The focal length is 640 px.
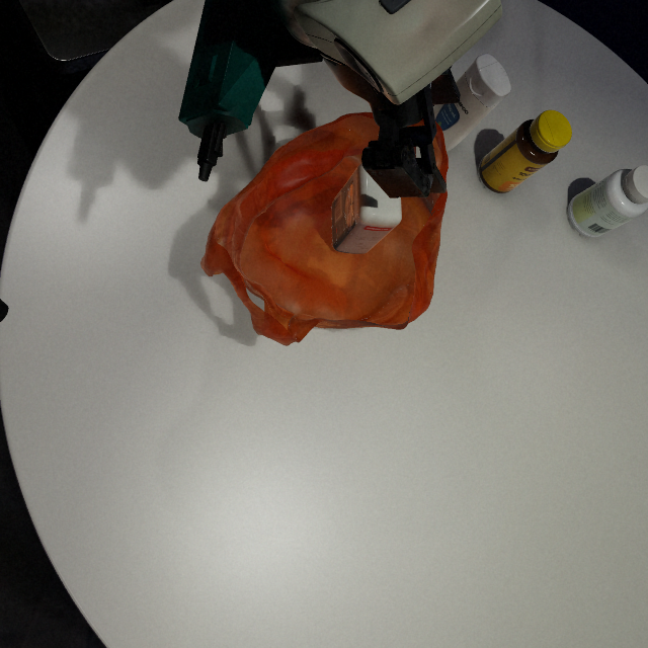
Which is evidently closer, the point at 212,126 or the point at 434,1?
the point at 434,1

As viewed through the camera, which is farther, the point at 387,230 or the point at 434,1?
the point at 387,230

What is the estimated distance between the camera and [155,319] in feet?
1.91

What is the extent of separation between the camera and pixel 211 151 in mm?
361

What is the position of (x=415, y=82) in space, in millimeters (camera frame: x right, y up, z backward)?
(42, 110, -291)

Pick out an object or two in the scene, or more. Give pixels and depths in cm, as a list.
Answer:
- brown bottle (492, 167): 70.4 cm
- white bottle (611, 203): 69.4 cm

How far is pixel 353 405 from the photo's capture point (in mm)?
622

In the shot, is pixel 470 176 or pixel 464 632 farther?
pixel 470 176

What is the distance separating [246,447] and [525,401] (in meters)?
0.30

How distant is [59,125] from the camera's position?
23.45 inches

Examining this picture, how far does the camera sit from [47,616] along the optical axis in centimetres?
139.8

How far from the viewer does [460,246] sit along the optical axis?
702 millimetres

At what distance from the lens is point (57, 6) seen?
754mm

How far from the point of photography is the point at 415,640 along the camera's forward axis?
588mm

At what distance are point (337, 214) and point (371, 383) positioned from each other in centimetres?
17.0

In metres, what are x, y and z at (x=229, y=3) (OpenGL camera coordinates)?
(-0.055, 0.185, -0.369)

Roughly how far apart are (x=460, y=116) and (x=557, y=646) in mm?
540

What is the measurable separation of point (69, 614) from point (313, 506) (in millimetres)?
1100
